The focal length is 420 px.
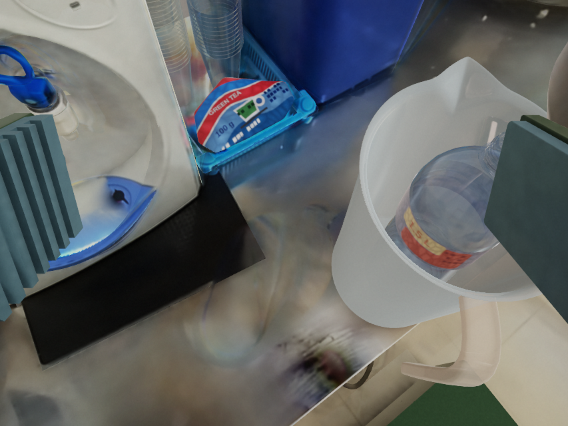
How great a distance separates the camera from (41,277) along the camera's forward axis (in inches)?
20.53

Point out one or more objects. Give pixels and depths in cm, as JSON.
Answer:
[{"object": "blue drip tray", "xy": [77, 257], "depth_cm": 48.2}, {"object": "black slab", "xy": [177, 247], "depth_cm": 58.3}]

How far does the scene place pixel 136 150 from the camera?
47.8 centimetres

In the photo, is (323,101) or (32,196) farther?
(323,101)

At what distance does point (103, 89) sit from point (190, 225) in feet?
0.83

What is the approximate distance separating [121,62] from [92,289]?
32.5 centimetres

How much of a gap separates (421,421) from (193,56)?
97.5 cm

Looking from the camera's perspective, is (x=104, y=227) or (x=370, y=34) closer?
(x=104, y=227)

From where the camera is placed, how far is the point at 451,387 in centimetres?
106.2

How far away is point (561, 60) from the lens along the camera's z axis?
178 millimetres

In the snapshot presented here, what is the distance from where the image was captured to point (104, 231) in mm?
494

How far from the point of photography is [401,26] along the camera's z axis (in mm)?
609

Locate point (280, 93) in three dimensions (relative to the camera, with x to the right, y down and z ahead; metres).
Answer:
(-0.005, -0.176, 0.621)

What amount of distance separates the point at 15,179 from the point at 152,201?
1.558ft

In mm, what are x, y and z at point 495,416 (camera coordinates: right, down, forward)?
(534, 512, 1038)

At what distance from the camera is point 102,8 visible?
0.30 m

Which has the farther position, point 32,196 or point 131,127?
point 131,127

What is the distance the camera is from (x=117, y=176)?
0.51m
